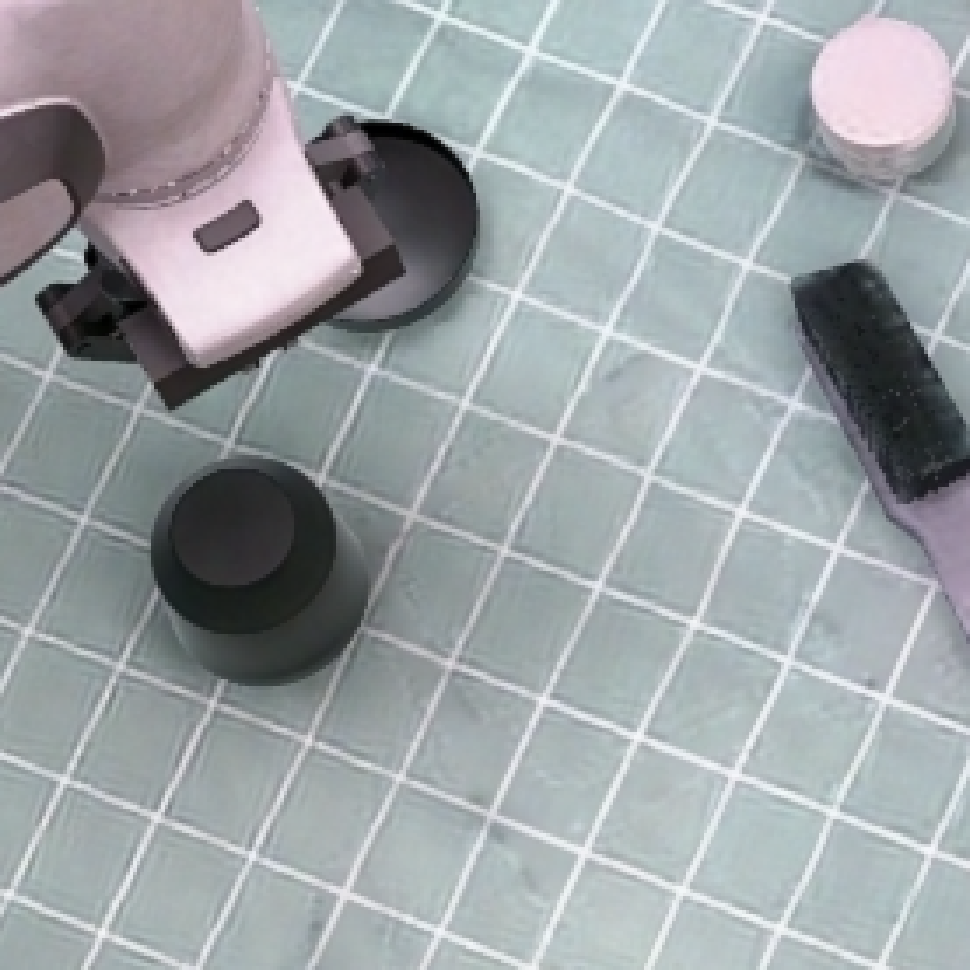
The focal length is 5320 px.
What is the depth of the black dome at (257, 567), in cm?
204.6
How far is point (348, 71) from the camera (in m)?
2.047
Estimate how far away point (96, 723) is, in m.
1.974
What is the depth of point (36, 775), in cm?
197.0
